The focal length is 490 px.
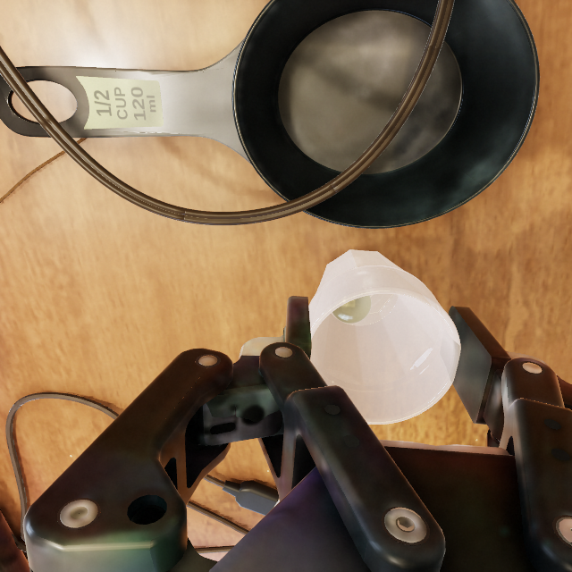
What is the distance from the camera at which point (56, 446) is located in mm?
255

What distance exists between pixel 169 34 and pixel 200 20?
1.3cm

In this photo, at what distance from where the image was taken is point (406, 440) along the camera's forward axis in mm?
248

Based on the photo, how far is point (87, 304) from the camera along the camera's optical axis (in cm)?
22.2

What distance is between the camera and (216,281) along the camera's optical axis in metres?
0.216

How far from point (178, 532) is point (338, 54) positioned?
0.164 metres

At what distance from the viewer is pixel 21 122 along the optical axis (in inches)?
6.29

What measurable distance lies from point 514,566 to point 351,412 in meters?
0.035

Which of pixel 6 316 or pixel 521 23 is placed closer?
pixel 521 23

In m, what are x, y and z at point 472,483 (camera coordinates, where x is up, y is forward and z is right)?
(-0.036, 0.088, 0.034)

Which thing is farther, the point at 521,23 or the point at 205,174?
the point at 205,174

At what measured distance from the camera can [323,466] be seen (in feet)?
0.276

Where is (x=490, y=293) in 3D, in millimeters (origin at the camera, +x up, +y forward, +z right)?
(-3, 216, 91)

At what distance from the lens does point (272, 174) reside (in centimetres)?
16.3

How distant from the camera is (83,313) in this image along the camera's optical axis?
0.224 metres

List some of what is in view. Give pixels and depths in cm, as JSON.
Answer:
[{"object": "black cable", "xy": [440, 27], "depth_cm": 13.8}]

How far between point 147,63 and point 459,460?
170 mm

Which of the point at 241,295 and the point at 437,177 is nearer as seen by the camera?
the point at 437,177
